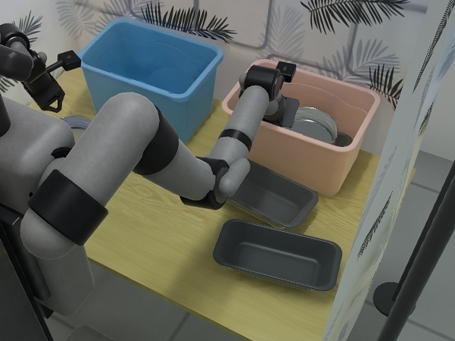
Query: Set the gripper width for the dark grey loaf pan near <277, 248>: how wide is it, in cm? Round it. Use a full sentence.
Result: Measured across, the dark grey loaf pan near <277, 248> comes to 12 cm.
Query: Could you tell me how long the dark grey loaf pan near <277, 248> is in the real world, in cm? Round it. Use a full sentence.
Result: Measured along its longest side, the dark grey loaf pan near <277, 248> is about 26 cm.
